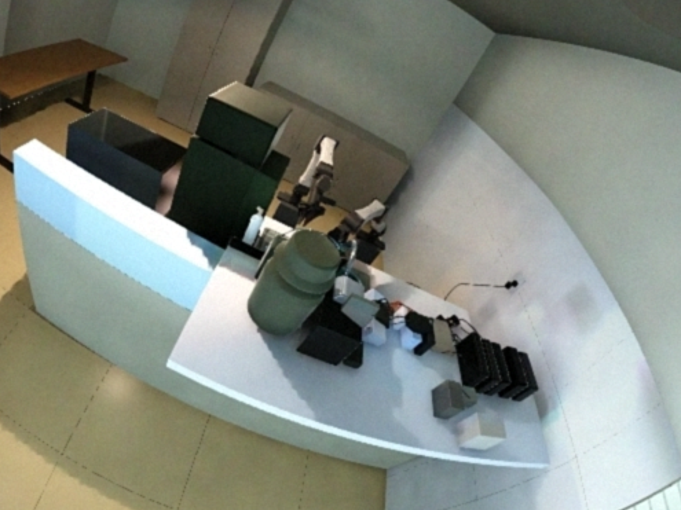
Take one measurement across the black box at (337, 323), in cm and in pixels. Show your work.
Actual span ≈ 23.4 cm
Opposite edges: (313, 357), (364, 288)
Apparent span = √((364 − 313)² + (357 − 288)²) = 86 px
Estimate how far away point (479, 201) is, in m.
2.280
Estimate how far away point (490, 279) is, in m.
1.793
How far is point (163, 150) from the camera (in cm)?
118.9
